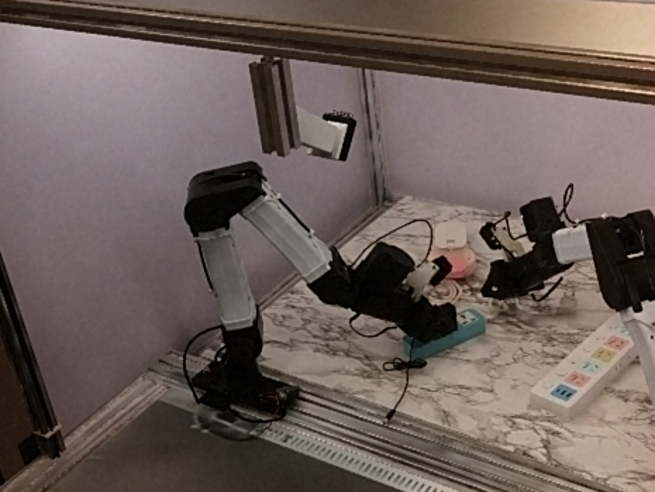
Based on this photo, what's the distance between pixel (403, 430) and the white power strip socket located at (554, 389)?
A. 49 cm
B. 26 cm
B.
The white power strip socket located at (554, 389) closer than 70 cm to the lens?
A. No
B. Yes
A.
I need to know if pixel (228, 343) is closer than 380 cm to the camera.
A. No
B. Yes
B.
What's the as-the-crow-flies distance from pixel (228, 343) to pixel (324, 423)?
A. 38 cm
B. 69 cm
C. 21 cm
C.
